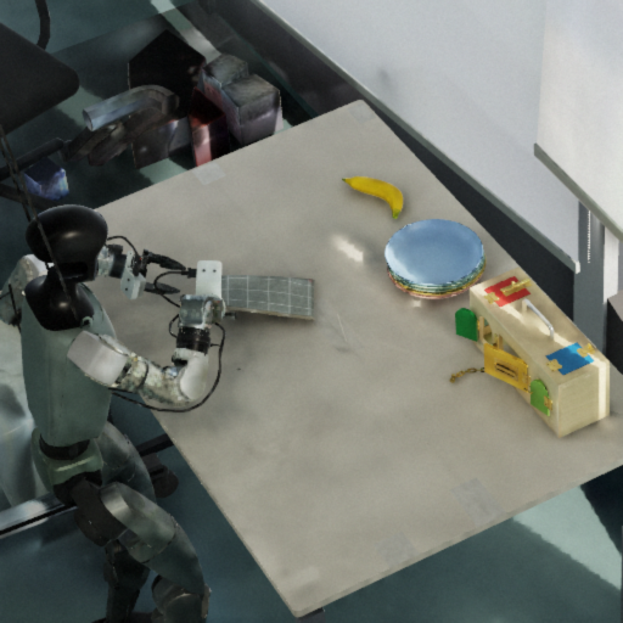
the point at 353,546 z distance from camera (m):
4.0
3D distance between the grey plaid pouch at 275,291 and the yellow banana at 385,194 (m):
0.4
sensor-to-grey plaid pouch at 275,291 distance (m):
4.5
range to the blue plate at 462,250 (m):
4.5
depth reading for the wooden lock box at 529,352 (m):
4.2
